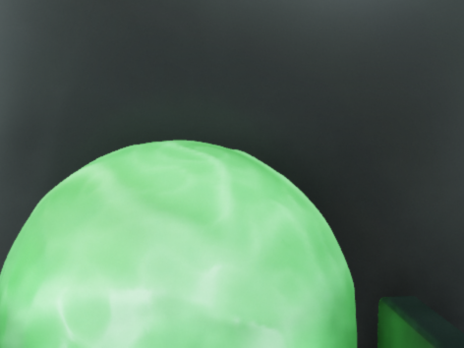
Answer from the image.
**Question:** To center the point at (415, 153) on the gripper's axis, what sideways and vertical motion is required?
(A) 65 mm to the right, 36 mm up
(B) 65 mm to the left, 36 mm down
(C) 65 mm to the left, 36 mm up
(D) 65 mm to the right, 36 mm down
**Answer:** (A)

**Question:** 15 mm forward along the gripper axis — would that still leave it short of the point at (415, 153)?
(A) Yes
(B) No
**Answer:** (A)

